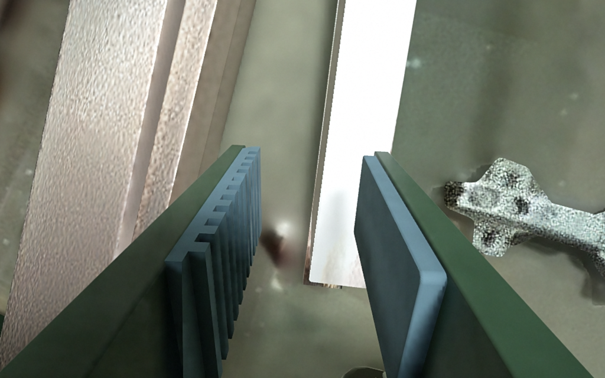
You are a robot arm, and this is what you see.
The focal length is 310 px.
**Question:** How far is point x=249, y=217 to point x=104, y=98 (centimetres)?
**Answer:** 7.4

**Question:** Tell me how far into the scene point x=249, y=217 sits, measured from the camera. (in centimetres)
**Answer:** 6.7

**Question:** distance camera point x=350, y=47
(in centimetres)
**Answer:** 10.6

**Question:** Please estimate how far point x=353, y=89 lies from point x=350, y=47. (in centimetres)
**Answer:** 1.4

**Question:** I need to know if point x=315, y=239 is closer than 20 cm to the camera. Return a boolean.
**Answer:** True

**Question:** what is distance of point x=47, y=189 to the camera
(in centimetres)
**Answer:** 10.5

